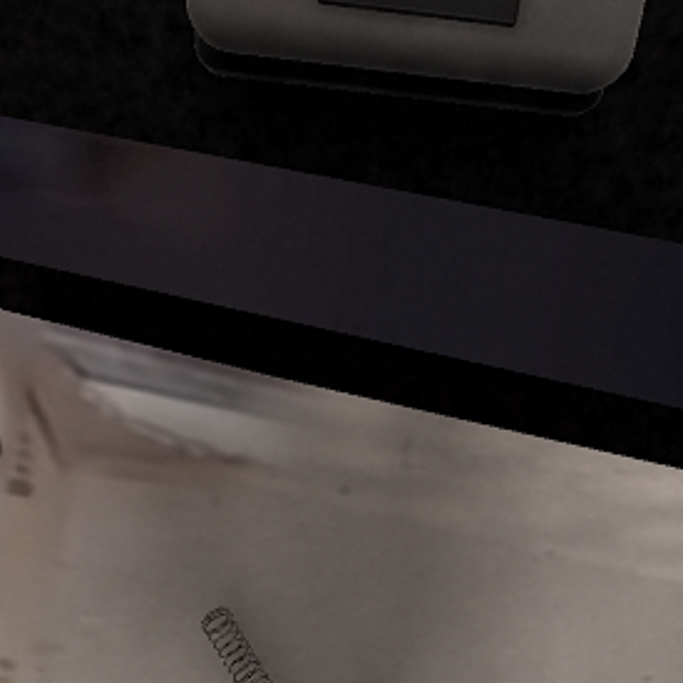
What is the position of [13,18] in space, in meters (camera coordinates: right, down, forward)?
(-0.432, -0.420, 0.758)

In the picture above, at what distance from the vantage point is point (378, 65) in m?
0.621

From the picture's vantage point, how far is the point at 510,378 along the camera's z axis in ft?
2.825

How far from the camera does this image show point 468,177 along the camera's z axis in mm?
803

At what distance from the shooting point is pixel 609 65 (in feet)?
1.953

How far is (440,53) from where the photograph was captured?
595 millimetres

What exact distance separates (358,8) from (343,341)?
16.88 inches

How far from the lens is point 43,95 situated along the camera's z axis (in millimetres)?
776

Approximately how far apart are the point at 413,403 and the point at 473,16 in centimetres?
51.3

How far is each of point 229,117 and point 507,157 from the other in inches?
15.39

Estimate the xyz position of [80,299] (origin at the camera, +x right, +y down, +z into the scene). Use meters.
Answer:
(-0.390, -0.059, 0.829)

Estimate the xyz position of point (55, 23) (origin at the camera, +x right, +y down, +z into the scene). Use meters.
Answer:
(-0.377, -0.414, 0.760)

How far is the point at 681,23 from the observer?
0.770m

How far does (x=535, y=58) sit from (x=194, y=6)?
35.0 cm

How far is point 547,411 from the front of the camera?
87.2 centimetres

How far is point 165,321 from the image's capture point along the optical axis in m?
0.837

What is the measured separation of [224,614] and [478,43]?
0.610 metres
